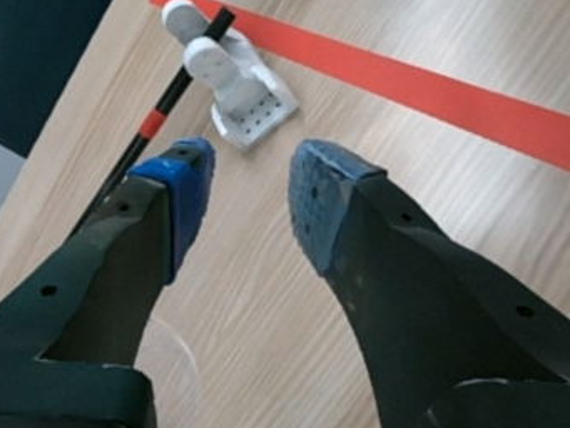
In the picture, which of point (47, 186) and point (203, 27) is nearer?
point (203, 27)

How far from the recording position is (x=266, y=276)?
0.849 ft

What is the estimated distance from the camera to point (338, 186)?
97 millimetres

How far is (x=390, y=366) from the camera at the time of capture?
0.089 metres

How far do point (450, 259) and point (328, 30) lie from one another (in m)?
0.237

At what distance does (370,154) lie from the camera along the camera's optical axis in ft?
0.806

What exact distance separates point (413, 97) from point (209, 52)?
0.108m

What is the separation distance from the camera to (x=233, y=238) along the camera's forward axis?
0.277 metres

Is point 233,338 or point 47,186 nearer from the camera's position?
point 233,338

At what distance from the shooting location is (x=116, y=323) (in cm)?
7.2

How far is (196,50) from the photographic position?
24.4cm

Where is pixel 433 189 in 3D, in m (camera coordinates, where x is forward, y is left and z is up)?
(0.226, -0.065, 0.012)

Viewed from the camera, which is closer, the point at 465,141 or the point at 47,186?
the point at 465,141

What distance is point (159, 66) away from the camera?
35.9cm

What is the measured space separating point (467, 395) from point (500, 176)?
0.600 ft

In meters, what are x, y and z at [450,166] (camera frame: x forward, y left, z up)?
(0.225, -0.072, 0.022)

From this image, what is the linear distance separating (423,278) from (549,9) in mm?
197

